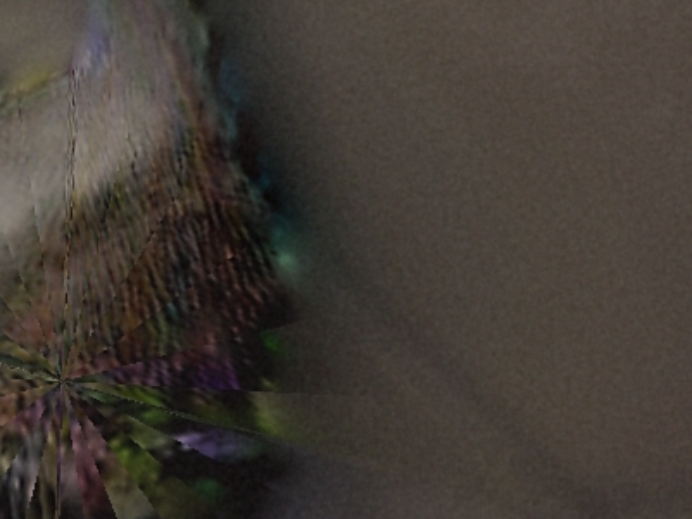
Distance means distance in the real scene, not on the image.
Prompt: Estimate the distance that separates the spot at pixel (666, 223) and the spot at pixel (270, 66).
Response: It comes to 91 mm.

Prompt: hey which is further back, the spot at pixel (152, 466) or the spot at pixel (666, 223)
Response: The spot at pixel (152, 466) is more distant.

Prompt: please estimate depth for the spot at pixel (195, 411)
Response: Roughly 136 mm from the viewpoint.

Prompt: Tell which is farther away: the spot at pixel (513, 128) or the spot at pixel (597, 406).
Response: The spot at pixel (597, 406), I'd say.

Prompt: Estimate the distance that separates the spot at pixel (306, 21) and the spot at pixel (597, 406).
Response: About 105 mm.

Prompt: Using depth, how far is the spot at pixel (513, 128) from the spot at pixel (195, 411)?
Response: The distance is about 95 mm.

Prompt: what depth is the spot at pixel (270, 66) at
Response: About 139 mm from the camera.

Prompt: At what distance from the camera does the spot at pixel (306, 21) appear?
Response: Maybe 124 mm.

